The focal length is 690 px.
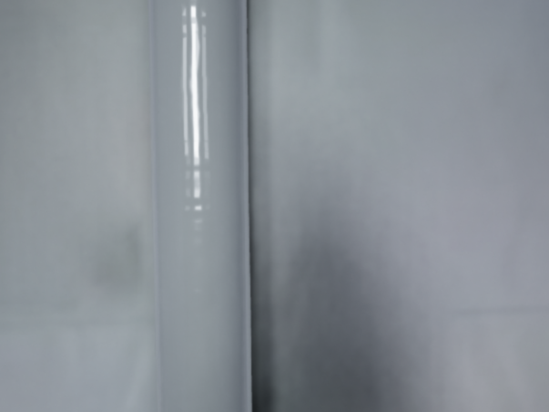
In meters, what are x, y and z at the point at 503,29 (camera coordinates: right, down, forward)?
(0.119, -0.092, 0.355)

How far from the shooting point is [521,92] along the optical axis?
35.7 centimetres

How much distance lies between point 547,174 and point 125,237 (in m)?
0.226

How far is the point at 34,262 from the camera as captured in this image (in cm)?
37.4

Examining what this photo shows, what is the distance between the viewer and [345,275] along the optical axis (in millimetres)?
368

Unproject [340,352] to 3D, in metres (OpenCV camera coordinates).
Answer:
(0.035, 0.078, 0.372)

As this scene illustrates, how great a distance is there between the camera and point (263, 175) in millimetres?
365

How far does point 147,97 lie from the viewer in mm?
364

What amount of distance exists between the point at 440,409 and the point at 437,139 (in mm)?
144

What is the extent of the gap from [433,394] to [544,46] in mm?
192

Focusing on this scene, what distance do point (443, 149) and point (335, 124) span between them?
0.058 m

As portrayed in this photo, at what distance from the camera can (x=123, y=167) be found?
36.7cm

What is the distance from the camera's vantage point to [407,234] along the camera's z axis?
365 mm

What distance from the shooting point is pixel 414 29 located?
1.168ft

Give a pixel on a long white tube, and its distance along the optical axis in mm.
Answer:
(193,375), 327 mm
